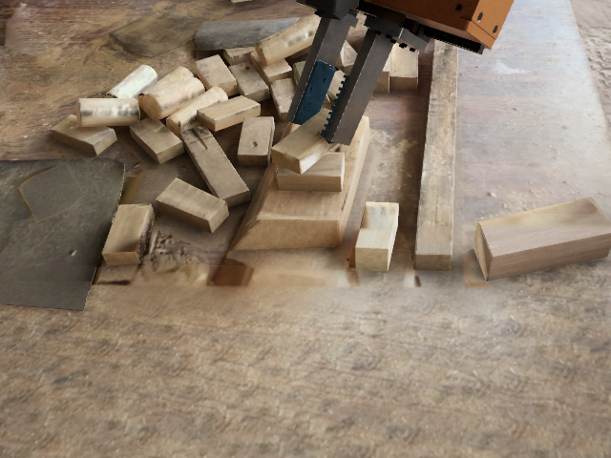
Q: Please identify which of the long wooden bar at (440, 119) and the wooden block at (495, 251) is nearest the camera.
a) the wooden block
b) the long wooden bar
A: a) the wooden block
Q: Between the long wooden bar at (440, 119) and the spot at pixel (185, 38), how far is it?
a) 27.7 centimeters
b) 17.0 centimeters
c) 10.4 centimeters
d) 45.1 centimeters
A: a) 27.7 centimeters
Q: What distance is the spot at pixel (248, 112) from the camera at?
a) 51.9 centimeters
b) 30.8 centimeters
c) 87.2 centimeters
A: a) 51.9 centimeters
